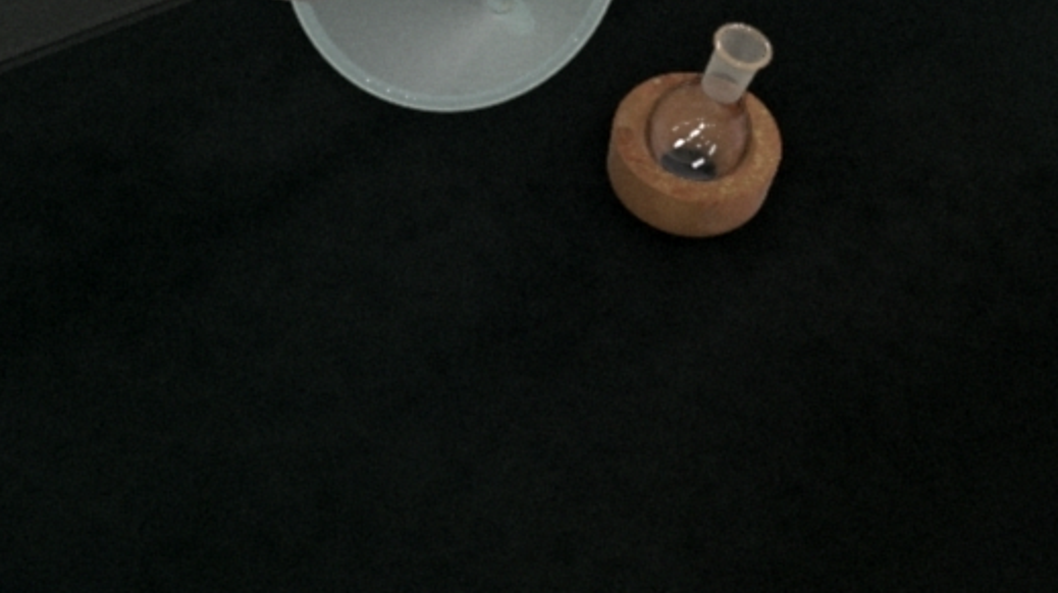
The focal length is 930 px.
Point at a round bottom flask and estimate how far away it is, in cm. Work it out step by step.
Pixel: (698, 109)
Endpoints: (687, 179), (725, 24)
Apparent size = sqrt((725 - 687)^2 + (179 - 24)^2) = 160 px
Physical size ≈ 7.3 cm
Distance from the camera = focal length * physical size / apparent size = 930 * 7.3 / 160 = 42.4 cm
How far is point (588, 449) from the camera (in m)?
0.38
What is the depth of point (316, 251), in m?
0.43
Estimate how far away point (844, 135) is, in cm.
48.3
